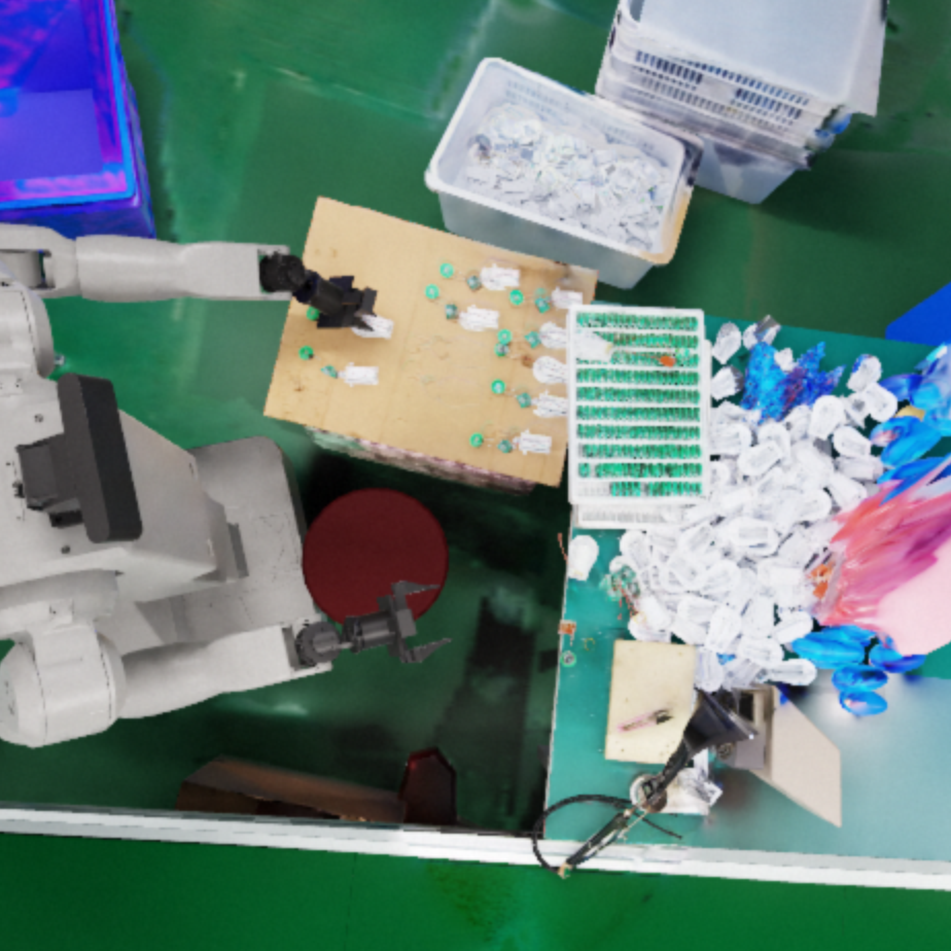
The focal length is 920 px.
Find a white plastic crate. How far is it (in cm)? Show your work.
Position in the image: (768, 23)
Opposite edges: (617, 9), (878, 96)
Apparent size = sqrt((878 - 617)^2 + (96 - 9)^2) = 275 px
Actual size ≈ 60.7 cm
Distance = focal length * actual size / apparent size = 920 * 60.7 / 275 = 203.1 cm
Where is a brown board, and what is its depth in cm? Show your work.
Position in the image: (439, 402)
Opposite edges: (410, 450), (464, 237)
Apparent size = sqrt((464 - 410)^2 + (450 - 237)^2) = 220 px
Actual size ≈ 45.1 cm
Distance = focal length * actual size / apparent size = 920 * 45.1 / 220 = 188.6 cm
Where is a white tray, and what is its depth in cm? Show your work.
Position in the image: (600, 490)
Opposite edges: (637, 307), (637, 504)
Apparent size = 504 - 307 = 197 px
Actual size ≈ 36.4 cm
Distance = focal length * actual size / apparent size = 920 * 36.4 / 197 = 170.0 cm
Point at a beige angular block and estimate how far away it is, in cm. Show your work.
Position in the image: (801, 781)
Opposite edges: (767, 782), (818, 729)
Apparent size = sqrt((818 - 767)^2 + (782 - 729)^2) = 74 px
Actual size ≈ 12.7 cm
Distance = focal length * actual size / apparent size = 920 * 12.7 / 74 = 157.9 cm
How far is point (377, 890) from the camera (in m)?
1.593
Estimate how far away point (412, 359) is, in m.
1.822
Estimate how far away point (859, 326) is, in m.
2.627
